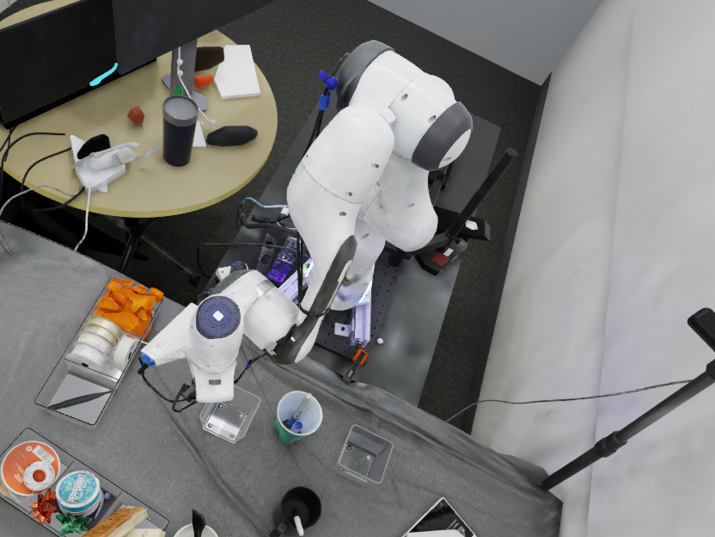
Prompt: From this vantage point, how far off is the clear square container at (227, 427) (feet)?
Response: 4.1

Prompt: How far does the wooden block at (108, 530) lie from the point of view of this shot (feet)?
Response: 3.2

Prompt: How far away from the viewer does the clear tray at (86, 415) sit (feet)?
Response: 3.8

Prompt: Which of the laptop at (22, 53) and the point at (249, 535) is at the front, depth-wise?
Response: point at (249, 535)

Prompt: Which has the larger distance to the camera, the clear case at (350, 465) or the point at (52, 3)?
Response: point at (52, 3)

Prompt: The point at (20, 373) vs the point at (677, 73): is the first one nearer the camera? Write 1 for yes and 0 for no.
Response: 1

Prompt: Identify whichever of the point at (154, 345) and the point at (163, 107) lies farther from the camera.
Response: point at (163, 107)

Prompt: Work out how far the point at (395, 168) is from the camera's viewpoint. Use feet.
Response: 3.4

